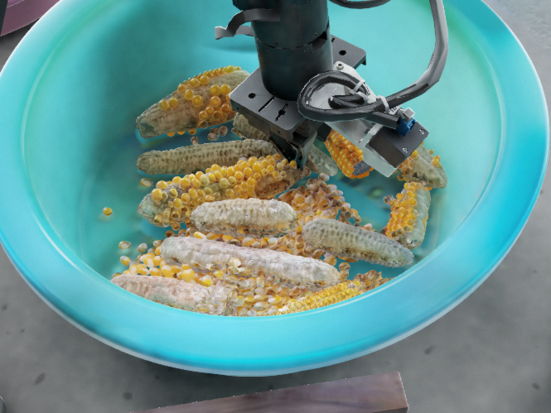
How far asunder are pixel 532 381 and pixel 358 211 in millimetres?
197

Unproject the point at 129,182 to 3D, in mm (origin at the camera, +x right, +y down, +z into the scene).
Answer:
(-133, -22, 758)

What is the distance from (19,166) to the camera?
596 mm

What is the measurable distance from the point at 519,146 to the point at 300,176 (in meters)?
0.22

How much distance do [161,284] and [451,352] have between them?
0.765 feet

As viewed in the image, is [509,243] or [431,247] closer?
[509,243]

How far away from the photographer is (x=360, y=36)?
0.76 meters

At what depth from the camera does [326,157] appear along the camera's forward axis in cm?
74.4

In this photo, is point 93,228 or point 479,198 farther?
point 93,228

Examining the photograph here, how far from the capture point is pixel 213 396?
643mm

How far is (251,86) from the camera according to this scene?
66.2 cm

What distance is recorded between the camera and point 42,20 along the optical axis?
26.85 inches

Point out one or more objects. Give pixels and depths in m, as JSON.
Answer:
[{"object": "short grey bare cob", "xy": [377, 250], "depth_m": 0.672}, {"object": "bare corn cob", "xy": [249, 225], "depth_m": 0.671}, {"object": "long pale bare cob", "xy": [322, 274], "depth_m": 0.642}, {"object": "large patchy corn cob", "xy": [229, 180], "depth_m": 0.700}, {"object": "big patchy corn cob", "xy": [186, 110], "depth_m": 0.760}]

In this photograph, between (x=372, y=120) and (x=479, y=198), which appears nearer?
(x=479, y=198)

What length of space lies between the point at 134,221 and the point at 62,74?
14.2cm

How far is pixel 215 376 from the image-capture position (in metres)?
0.65

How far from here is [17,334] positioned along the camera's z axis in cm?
67.6

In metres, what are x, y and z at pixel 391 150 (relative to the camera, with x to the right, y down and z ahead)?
(0.086, -0.042, 0.621)
